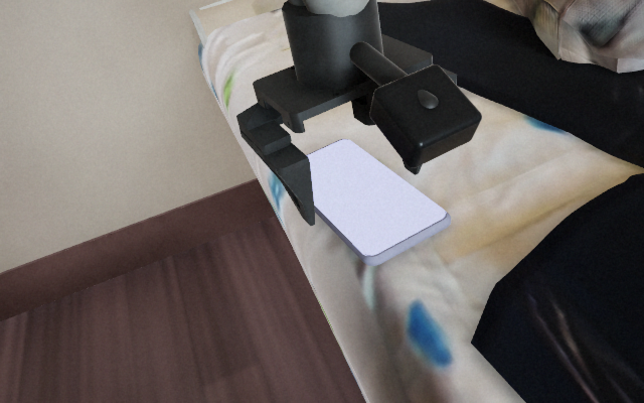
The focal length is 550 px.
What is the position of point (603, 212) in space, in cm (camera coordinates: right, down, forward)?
(18.2, 0.7, 35.4)

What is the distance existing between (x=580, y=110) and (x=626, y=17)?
0.405 ft

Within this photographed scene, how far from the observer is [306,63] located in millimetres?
325

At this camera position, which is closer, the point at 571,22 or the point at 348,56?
the point at 348,56

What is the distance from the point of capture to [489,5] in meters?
0.66

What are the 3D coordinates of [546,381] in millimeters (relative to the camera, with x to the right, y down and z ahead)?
(111, 89, 270)

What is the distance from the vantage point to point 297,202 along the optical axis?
38.7cm

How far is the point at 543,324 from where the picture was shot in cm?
29.6

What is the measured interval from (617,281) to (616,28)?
29.3 centimetres

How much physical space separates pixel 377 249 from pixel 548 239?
10.9cm

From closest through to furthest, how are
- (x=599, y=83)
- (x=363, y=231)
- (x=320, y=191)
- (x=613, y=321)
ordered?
(x=613, y=321)
(x=363, y=231)
(x=320, y=191)
(x=599, y=83)

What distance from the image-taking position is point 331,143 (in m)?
0.49

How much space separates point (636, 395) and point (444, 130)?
153 millimetres

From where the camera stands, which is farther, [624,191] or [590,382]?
[624,191]

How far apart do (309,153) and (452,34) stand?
254 millimetres

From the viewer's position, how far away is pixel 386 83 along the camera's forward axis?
29.1cm

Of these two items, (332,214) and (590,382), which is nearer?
(590,382)

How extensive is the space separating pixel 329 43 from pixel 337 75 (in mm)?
19

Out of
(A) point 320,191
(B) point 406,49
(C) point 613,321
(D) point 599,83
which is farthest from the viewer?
(D) point 599,83

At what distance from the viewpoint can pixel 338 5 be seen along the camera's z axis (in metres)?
0.29

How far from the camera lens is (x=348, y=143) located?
48.2 centimetres

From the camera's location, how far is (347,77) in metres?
0.32

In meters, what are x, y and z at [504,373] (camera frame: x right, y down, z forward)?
(0.094, 0.088, 0.281)
